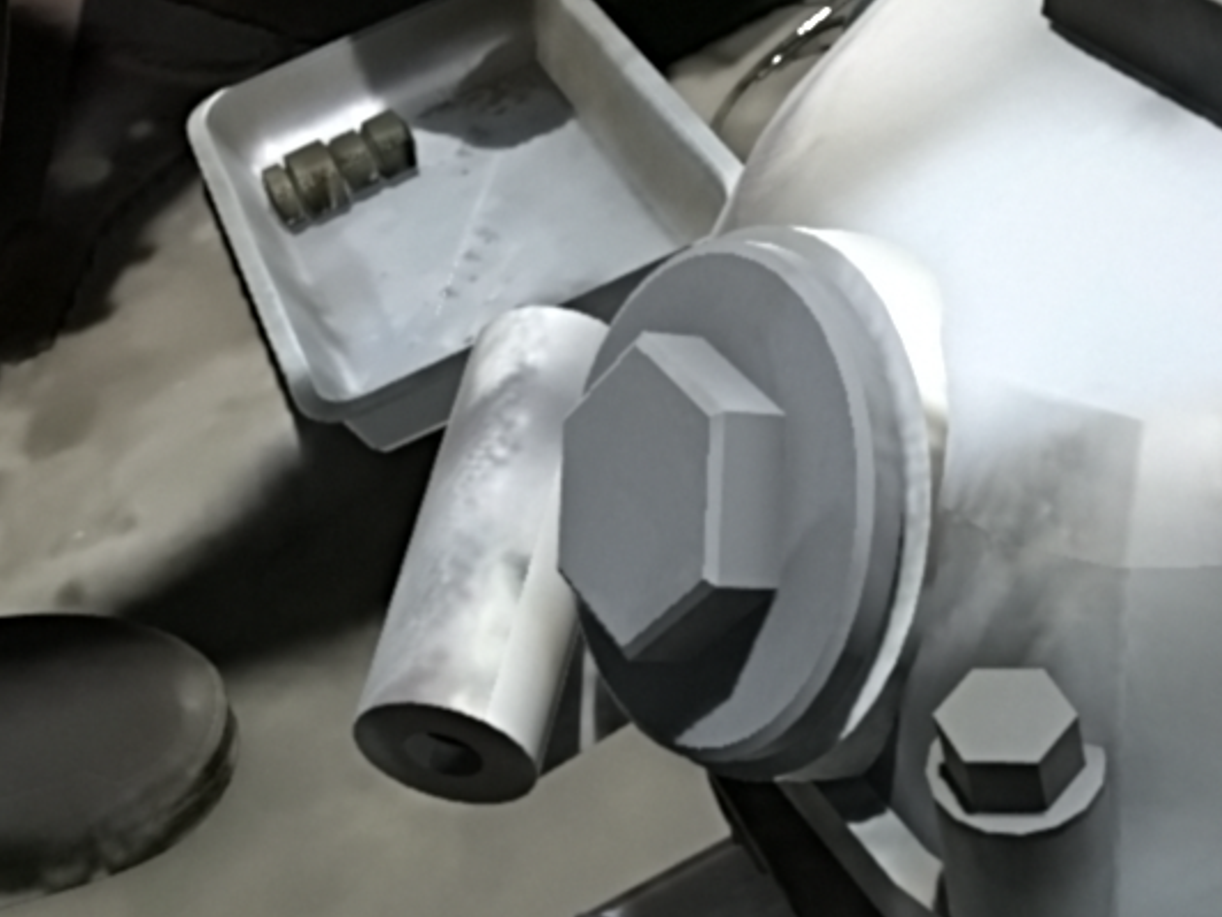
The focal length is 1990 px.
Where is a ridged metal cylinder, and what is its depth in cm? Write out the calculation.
Position in the image: (357, 155)
Edge pixels: (271, 202), (411, 132)
Span in the image = √((411 − 271)² + (202 − 132)²) = 157 px
True span ≈ 8.1 cm
Depth = focal length × true span / span in the image = 1990 × 8.1 / 157 = 102.7 cm
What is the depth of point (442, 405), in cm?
86.8
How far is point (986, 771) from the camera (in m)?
0.125
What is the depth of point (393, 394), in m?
0.837
